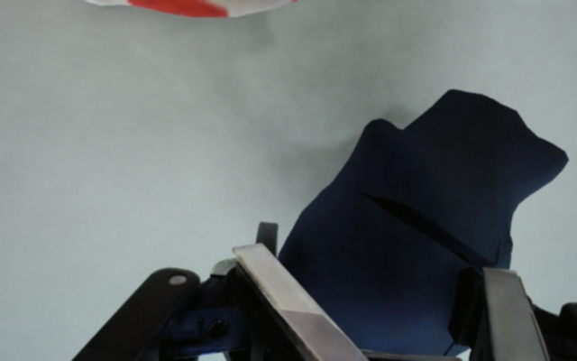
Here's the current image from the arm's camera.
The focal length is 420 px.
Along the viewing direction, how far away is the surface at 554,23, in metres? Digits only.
0.261
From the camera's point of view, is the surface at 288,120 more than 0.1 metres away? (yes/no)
yes
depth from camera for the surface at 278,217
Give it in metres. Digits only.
0.227
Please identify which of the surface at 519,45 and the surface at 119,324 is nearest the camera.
surface at 119,324
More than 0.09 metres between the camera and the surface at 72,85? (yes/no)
yes
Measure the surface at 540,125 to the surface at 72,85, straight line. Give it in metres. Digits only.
0.281
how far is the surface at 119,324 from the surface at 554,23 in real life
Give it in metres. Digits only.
0.294
